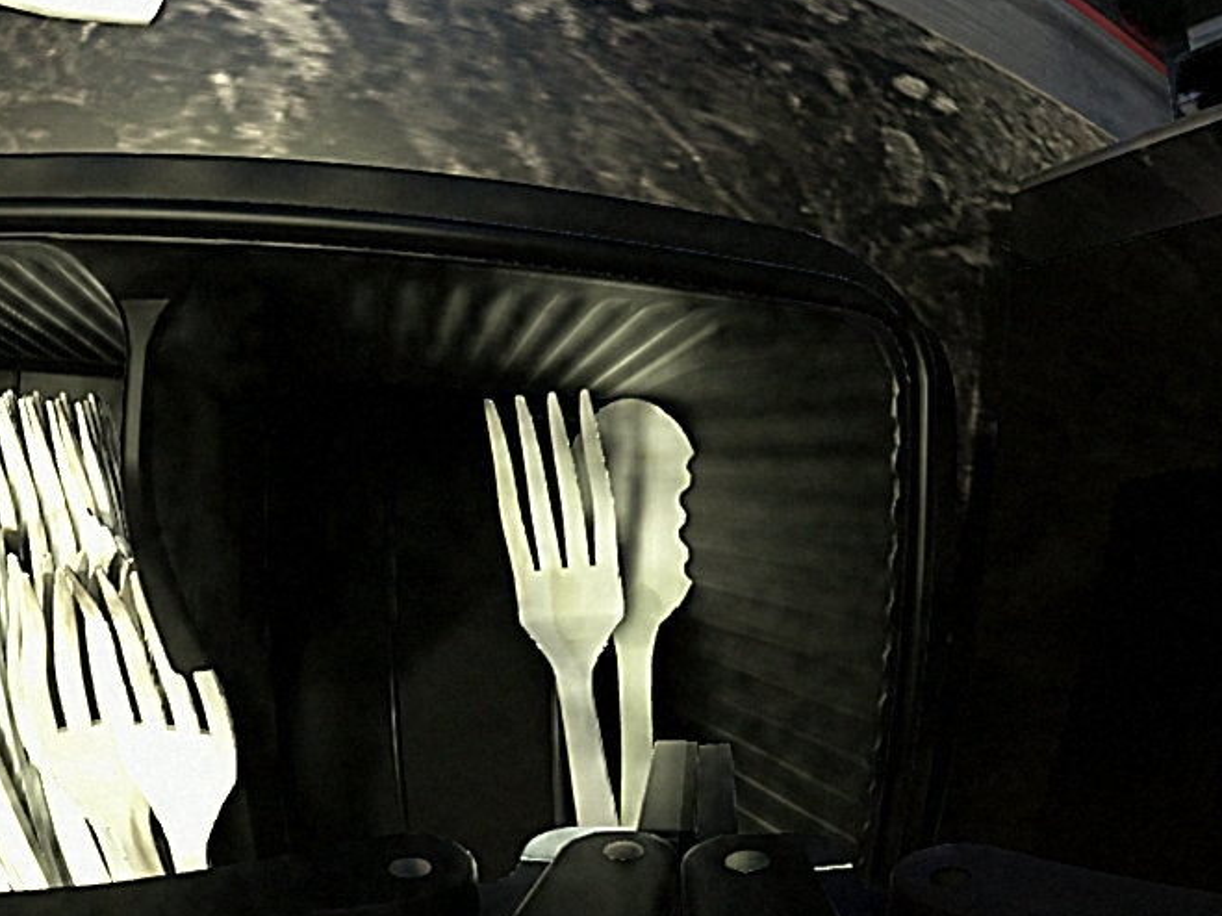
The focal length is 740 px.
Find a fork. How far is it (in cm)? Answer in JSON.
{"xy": [572, 596], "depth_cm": 16.1}
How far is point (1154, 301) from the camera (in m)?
0.158
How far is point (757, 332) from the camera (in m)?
0.121
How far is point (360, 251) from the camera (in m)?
0.083
